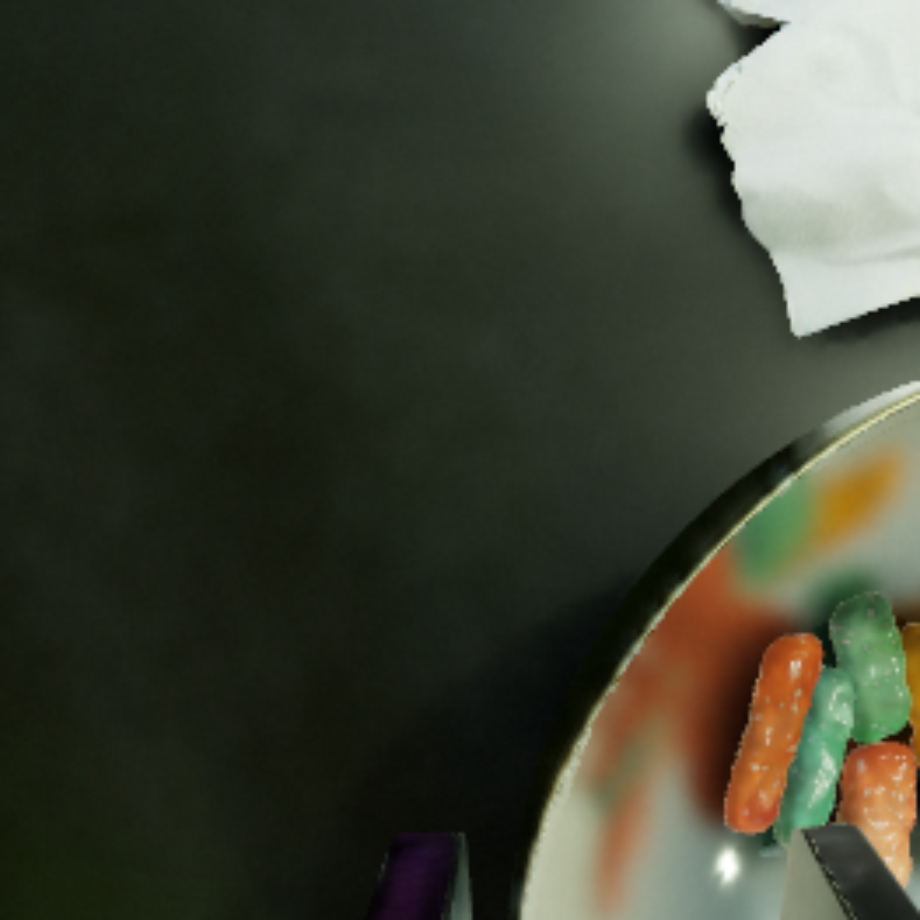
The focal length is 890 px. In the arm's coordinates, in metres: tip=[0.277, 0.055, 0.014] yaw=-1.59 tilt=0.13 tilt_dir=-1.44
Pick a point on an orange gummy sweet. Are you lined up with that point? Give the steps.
Orange gummy sweet: pixel (767, 729)
Spot straight below the gripper: (576, 788)
Error right in the image ≈ 0.033 m
Error up in the image ≈ 0.000 m
Image right, in the arm's axes = (cos(yaw), sin(yaw)) = (cos(-1.59), sin(-1.59)) = (-0.019, -1.000)
Image up, in the arm's axes = (-sin(yaw), cos(yaw)) = (1.000, -0.019)
Move = error right × image right + error up × image up = 0.033 × (-0.019, -1.000) + 0.000 × (1.000, -0.019) = (-0.001, -0.033) m
Target = tip + move = (0.277, 0.055) + (-0.001, -0.033) = (0.276, 0.022) m
Distance to move = √((-0.001)² + (-0.033)²) = 0.033 m
Lined up (within 0.02 m)? 0.033 ≥ 0.02, so no
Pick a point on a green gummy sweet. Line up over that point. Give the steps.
Green gummy sweet: pixel (827, 711)
Spot straight below the gripper: (576, 788)
Error right in the image ≈ 0.043 m
Error up in the image ≈ 0.001 m
Image right, in the arm's axes = (cos(yaw), sin(yaw)) = (cos(-1.59), sin(-1.59)) = (-0.019, -1.000)
Image up, in the arm's axes = (-sin(yaw), cos(yaw)) = (1.000, -0.019)
Move = error right × image right + error up × image up = 0.043 × (-0.019, -1.000) + 0.001 × (1.000, -0.019) = (0.000, -0.043) m
Target = tip + move = (0.277, 0.055) + (0.000, -0.043) = (0.277, 0.012) m
Distance to move = √(0.000² + (-0.043)²) = 0.043 m
Lined up before the move (within 0.02 m)? 0.043 ≥ 0.02, so no
